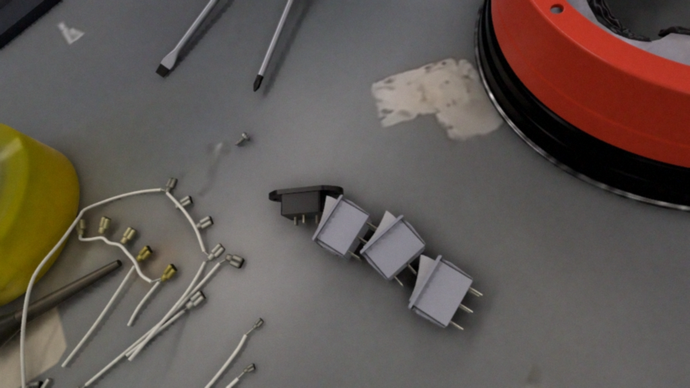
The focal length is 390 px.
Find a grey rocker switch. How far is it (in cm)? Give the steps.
Pixel: (396, 238)
Edges: (380, 274), (411, 226)
Size in the image = sqrt((411 - 380)**2 + (274 - 226)**2) = 57 px
Real size ~ 3.0 cm
Depth = focal length * real size / size in the image = 390 * 3.0 / 57 = 20.5 cm
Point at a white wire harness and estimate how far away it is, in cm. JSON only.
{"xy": [218, 247], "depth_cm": 26.0}
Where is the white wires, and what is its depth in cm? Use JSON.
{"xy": [148, 251], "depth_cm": 26.7}
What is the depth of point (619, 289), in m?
0.195
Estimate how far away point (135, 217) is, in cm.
28.9
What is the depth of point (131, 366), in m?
0.247
